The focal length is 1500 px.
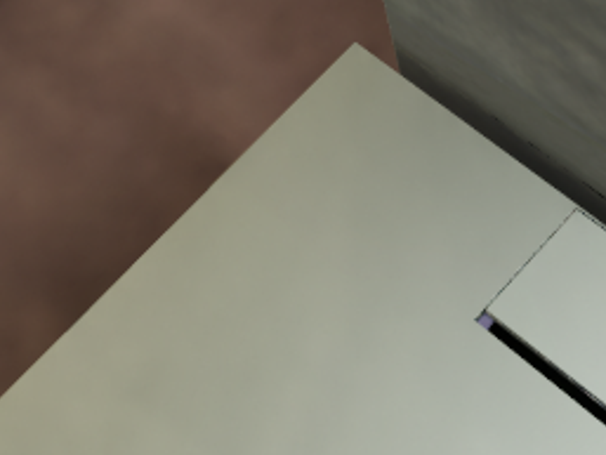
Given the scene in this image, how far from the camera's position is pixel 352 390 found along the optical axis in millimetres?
1588

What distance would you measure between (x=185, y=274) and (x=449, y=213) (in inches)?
11.87

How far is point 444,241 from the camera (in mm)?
1640

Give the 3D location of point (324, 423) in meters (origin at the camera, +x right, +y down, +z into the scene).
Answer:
(0.022, 0.206, 1.579)

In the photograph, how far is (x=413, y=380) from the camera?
1.58 meters

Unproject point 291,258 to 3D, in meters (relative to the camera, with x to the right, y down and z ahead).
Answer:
(-0.013, 0.034, 1.663)

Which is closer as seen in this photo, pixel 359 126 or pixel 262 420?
pixel 262 420

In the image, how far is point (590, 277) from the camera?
5.228 ft

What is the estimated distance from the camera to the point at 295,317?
163.3 centimetres

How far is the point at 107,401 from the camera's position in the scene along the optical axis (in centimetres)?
163.0

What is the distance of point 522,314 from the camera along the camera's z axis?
5.214ft

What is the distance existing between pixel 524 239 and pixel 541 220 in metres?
0.03

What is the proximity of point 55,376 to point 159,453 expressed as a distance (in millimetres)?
153

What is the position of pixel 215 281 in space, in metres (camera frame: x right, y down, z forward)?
(-0.097, 0.060, 1.667)

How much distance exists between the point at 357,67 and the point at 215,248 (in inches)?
10.76

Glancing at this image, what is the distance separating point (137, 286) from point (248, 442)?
0.742 feet

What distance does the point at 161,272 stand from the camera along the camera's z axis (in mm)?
1683

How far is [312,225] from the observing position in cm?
167.5

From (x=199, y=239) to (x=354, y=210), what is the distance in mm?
178
